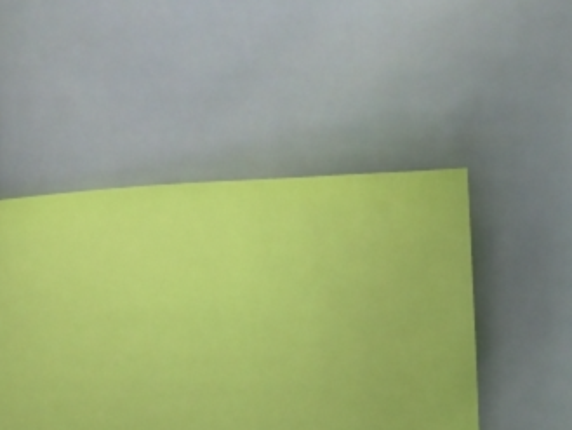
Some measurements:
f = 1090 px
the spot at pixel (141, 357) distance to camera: 5.5 in.
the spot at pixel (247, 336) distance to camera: 5.5 in.
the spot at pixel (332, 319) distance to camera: 5.5 in.
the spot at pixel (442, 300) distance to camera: 5.4 in.
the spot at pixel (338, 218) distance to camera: 5.3 in.
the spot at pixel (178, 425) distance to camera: 5.6 in.
